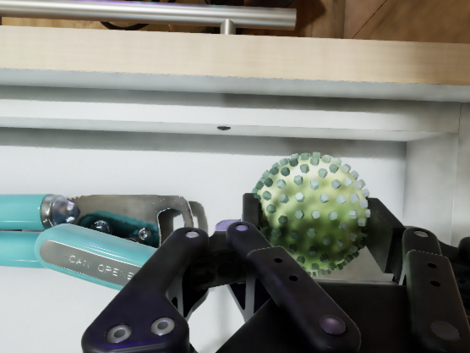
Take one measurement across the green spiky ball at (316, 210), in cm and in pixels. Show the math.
True size ~ 6.2 cm
Opposite edges: (265, 170), (364, 247)
Size in pixels = sqrt((364 - 265)**2 + (247 - 170)**2) = 125 px
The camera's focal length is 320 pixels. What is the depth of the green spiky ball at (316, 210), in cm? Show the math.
Distance from the camera = focal length * true size / size in pixels = 320 * 6.2 / 125 = 15.9 cm
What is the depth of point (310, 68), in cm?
13.6
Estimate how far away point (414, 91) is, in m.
0.149
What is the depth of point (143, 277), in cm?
9.3
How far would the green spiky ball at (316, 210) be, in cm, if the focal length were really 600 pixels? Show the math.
Distance from the camera = focal length * true size / size in pixels = 600 * 6.2 / 125 = 29.8 cm
